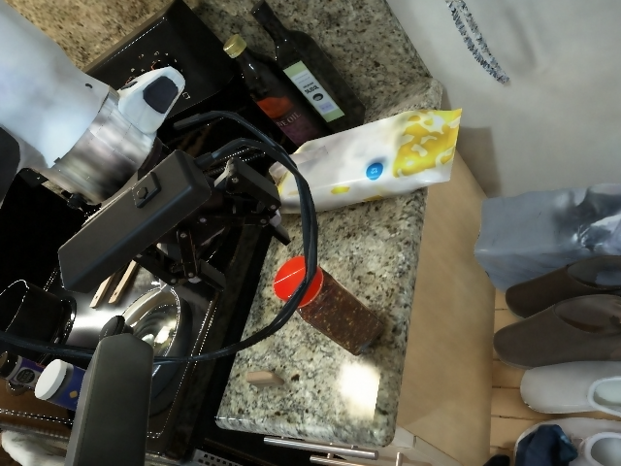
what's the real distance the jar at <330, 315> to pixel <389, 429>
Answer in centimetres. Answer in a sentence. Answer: A string stretched from the jar at <330, 315> to pixel <389, 429> would measure 14.5 cm.
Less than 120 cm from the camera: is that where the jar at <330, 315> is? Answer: yes
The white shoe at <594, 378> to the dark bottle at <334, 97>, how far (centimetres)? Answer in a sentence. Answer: The white shoe at <594, 378> and the dark bottle at <334, 97> sit about 61.1 cm from each other.
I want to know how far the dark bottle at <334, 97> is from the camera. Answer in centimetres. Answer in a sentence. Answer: The distance between the lens and the dark bottle at <334, 97> is 83.8 cm.
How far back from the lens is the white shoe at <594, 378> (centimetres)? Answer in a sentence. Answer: The range from the camera to the white shoe at <594, 378> is 75.2 cm.
